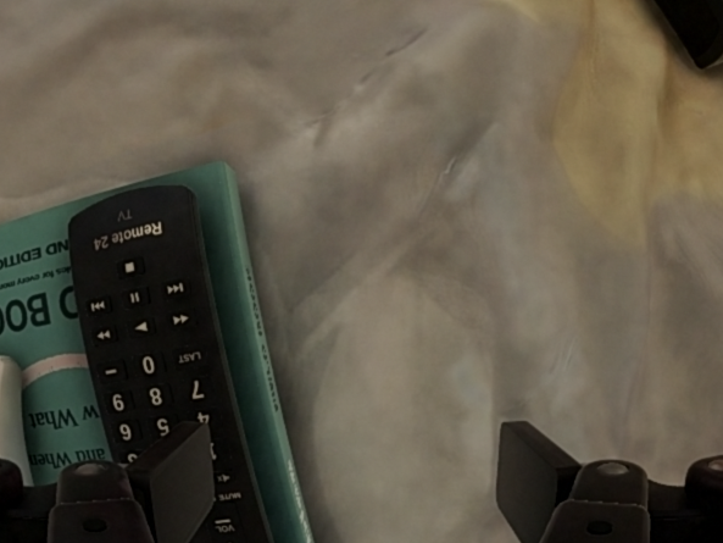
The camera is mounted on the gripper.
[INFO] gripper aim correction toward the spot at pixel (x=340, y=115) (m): left 0.007 / up 0.115
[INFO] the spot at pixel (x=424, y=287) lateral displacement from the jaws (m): right 0.028
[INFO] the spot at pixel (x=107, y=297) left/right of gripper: left
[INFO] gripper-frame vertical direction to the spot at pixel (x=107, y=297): up
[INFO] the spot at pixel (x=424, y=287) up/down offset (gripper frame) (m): up 0.042
